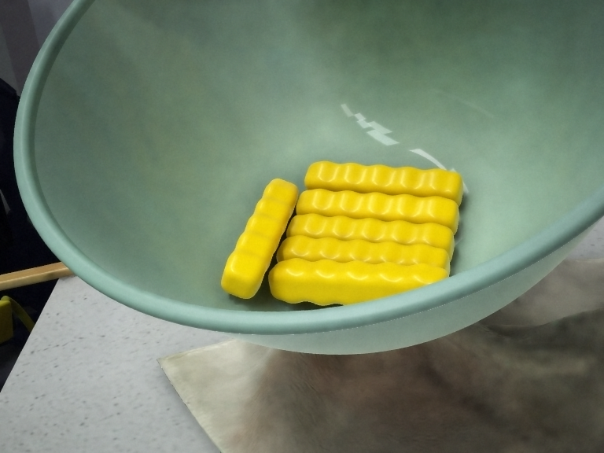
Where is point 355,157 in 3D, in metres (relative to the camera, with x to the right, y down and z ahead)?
(0.020, -0.025, 0.244)

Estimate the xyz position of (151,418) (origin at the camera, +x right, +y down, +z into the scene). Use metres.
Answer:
(-0.068, 0.086, 0.302)

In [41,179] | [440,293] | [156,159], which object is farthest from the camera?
[156,159]

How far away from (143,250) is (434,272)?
0.264 feet

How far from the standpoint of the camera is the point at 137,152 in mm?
212

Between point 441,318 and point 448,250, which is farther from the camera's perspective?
point 448,250

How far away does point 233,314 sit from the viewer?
12.3 centimetres

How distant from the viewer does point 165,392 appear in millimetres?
321

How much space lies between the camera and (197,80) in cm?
23.3

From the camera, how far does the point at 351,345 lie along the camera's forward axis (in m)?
0.141

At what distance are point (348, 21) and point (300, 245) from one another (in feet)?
0.289

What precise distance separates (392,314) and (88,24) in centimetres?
14.0

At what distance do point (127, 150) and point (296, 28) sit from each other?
0.258 feet

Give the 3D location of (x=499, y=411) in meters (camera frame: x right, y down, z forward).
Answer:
(0.079, 0.074, 0.270)

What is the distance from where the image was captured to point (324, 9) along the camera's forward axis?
0.790 ft

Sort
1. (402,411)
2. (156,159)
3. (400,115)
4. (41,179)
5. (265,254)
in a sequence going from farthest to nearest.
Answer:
(402,411) → (400,115) → (156,159) → (265,254) → (41,179)

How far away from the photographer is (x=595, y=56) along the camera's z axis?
186 mm

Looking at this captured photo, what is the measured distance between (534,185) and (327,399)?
13.5 cm

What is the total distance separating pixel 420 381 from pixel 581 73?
0.157 metres

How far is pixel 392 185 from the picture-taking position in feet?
0.717

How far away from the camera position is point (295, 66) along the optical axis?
247 mm

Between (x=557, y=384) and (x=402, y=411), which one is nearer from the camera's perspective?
(x=557, y=384)

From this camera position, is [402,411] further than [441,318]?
Yes
